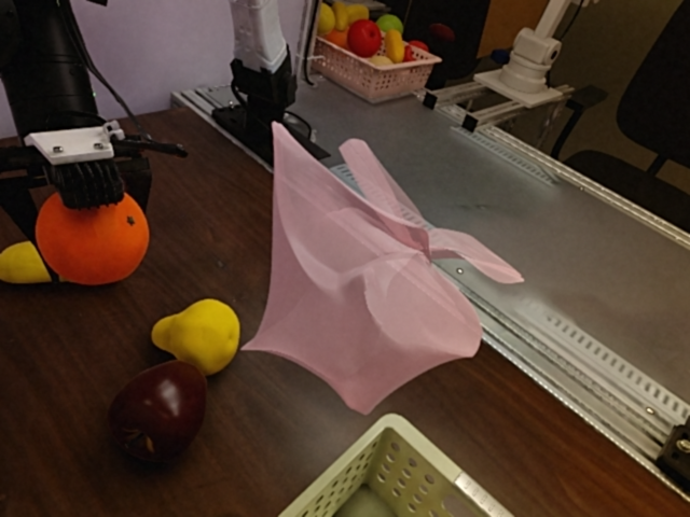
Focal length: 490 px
| the point at [486, 197] distance to camera (centimeters) | 85.2 |
| front-most of the pink basket at [341, 51], the pale green plastic basket at [366, 481] | pale green plastic basket |
| farther from lens, the dark red apple at [170, 414] or the yellow pear at [212, 333] | yellow pear |
